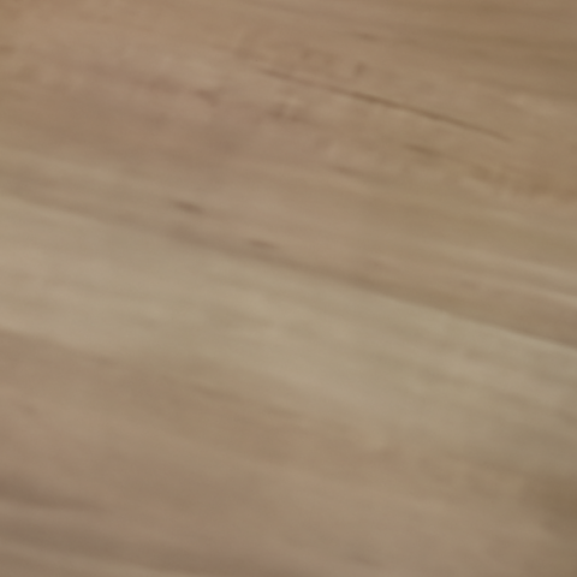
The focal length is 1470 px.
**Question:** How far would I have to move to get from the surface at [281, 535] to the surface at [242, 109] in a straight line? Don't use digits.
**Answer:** Nine centimetres.

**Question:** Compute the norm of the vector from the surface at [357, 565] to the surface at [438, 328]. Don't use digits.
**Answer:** Five centimetres.

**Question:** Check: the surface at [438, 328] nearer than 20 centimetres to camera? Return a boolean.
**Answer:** False

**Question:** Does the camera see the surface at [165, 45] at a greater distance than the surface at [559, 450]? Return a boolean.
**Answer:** True

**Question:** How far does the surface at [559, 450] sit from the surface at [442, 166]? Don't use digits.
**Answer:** Six centimetres.

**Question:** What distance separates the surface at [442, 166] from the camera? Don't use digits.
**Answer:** Twenty-seven centimetres.

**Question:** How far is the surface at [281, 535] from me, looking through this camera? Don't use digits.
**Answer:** Twenty-three centimetres.

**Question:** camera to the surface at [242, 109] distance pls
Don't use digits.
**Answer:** Twenty-eight centimetres.

